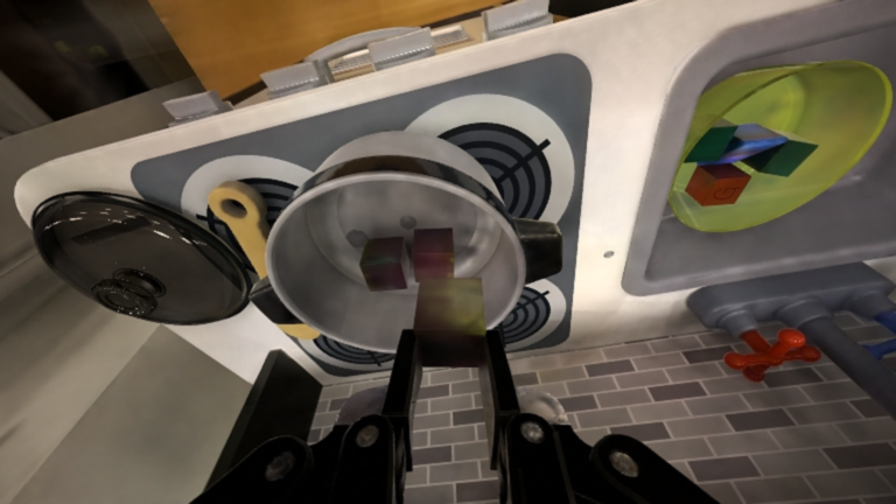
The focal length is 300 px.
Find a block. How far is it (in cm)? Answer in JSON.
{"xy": [454, 328], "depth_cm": 10.2}
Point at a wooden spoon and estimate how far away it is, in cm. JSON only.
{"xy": [219, 197], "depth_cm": 16.6}
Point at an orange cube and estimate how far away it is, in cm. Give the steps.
Position in the image: (706, 180)
Opposite edges: (702, 206), (729, 163)
Apparent span = √((729 - 702)² + (206 - 163)²) = 51 px
Physical span ≈ 4.0 cm
Distance = focal length · physical span / apparent span = 300 · 4.0 / 51 = 23.5 cm
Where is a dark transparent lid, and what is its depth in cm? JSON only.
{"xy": [148, 279], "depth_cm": 19.3}
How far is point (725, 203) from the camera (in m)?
0.243
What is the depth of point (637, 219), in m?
0.197
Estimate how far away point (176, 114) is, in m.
0.199
